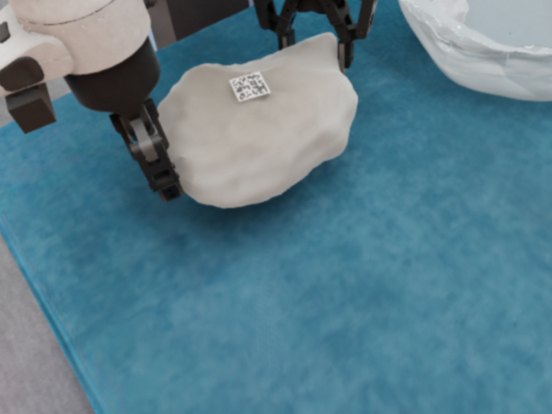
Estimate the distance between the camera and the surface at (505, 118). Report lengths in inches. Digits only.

28.0

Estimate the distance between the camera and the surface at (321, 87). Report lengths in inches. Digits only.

22.8

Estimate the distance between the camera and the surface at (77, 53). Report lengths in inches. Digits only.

17.0

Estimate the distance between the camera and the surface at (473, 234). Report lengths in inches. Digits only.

24.3

